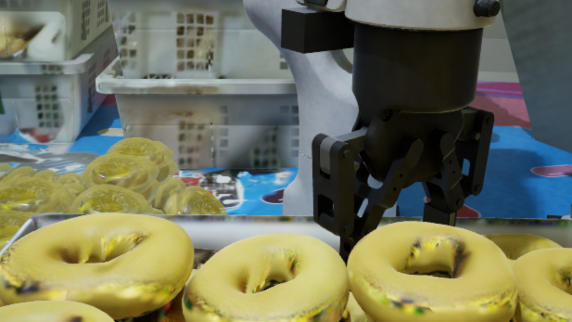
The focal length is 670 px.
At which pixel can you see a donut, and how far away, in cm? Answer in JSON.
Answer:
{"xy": [104, 250], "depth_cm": 33.5}

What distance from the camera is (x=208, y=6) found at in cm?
110.1

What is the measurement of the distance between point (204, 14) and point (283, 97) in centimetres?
19.2

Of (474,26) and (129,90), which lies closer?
(474,26)

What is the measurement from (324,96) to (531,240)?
1.248ft

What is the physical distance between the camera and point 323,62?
2.576 feet

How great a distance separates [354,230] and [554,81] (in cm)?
95.9

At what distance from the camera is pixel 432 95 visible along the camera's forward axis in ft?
1.24

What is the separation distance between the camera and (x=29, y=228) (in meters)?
0.47

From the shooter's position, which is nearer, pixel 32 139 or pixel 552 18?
pixel 552 18

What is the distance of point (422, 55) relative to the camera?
1.214 ft

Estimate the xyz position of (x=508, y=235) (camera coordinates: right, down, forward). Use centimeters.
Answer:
(15.4, 5.1, 46.7)

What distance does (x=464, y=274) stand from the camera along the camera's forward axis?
1.019ft

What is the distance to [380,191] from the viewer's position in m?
0.41

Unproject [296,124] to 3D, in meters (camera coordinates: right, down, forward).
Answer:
(0.018, -0.063, 1.179)

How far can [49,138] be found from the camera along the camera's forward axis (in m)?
1.33

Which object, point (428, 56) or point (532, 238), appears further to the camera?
point (532, 238)

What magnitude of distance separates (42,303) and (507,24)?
3.786 ft
